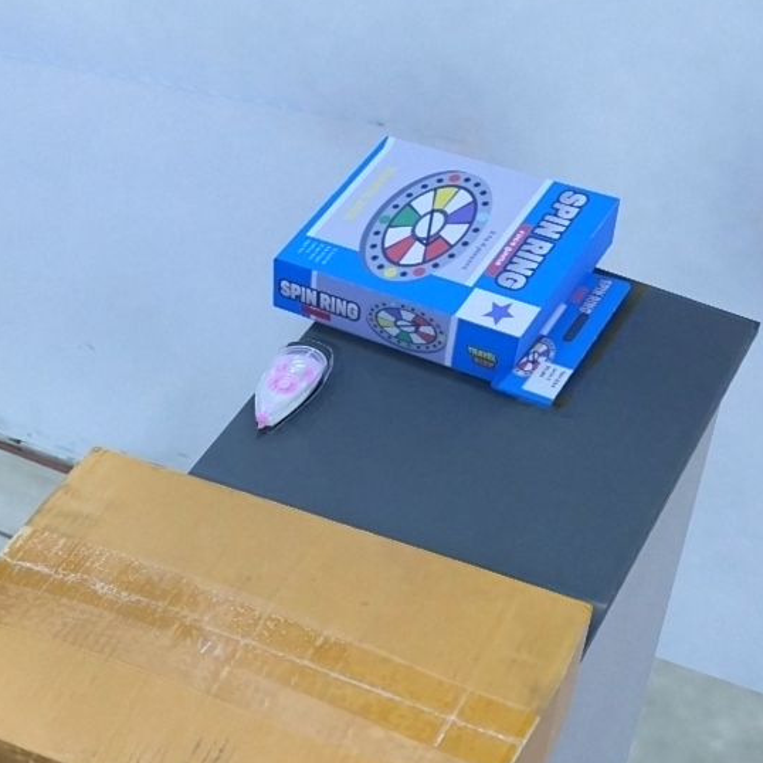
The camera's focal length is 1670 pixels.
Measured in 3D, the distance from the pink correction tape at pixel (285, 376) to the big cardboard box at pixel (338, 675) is 1.1 ft.
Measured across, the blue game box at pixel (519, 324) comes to 0.8 ft.
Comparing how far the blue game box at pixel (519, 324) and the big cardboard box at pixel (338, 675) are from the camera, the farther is the blue game box.
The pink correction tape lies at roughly 4.1 ft from the camera.
